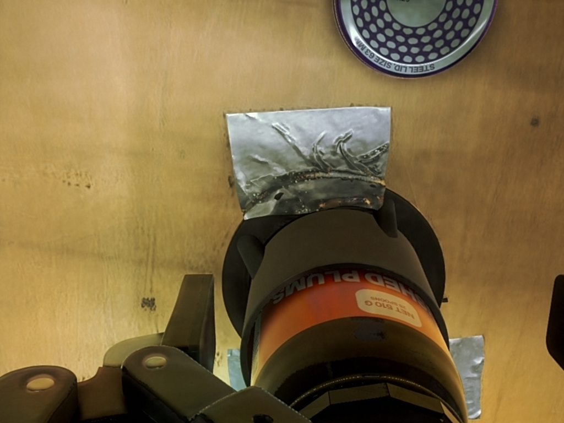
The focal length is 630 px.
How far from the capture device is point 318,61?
26.8 cm

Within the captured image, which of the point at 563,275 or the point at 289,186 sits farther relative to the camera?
the point at 289,186

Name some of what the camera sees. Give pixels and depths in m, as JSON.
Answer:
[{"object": "black holder", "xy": [308, 240], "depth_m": 0.250}]

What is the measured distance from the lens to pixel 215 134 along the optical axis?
0.911ft

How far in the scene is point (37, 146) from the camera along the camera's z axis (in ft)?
0.916

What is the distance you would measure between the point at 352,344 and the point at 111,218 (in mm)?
149

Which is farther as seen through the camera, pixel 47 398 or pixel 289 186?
pixel 289 186

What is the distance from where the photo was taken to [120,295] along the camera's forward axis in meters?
0.302

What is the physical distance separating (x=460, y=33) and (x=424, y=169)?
61 millimetres

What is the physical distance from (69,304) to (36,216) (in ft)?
0.151

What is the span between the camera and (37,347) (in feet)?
1.021

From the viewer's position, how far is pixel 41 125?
276mm

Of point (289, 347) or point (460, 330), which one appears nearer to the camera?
point (289, 347)

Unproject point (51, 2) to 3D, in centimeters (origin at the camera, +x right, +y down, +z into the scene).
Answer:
(-9.5, -8.7, 26.0)

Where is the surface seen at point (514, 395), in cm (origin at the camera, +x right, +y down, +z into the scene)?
(11.9, 9.4, 32.1)

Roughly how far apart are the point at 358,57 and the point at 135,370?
0.631 feet

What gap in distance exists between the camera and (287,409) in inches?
3.54

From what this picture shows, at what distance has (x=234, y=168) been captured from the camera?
282mm
